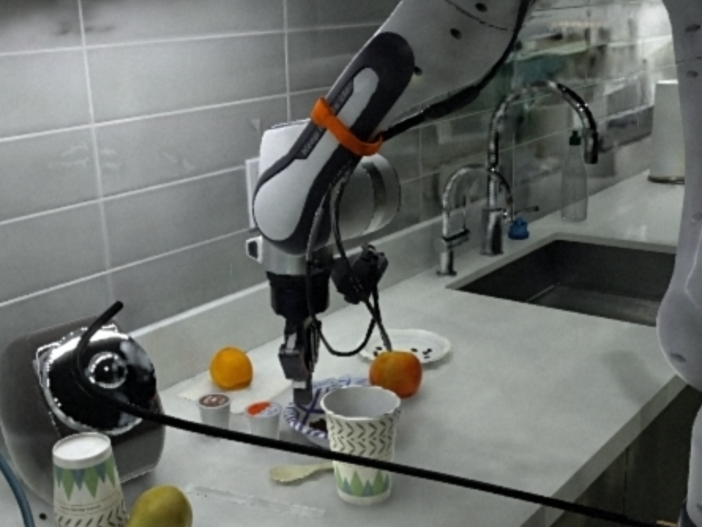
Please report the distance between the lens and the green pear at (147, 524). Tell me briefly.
It's roughly 0.85 m from the lens.

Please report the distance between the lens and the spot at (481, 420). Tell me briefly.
It's roughly 1.16 m from the lens.

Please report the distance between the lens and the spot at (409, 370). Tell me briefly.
It's roughly 1.21 m from the lens.

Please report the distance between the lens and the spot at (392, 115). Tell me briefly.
It's roughly 0.82 m from the lens.

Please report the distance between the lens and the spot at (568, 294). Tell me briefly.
It's roughly 2.07 m from the lens.

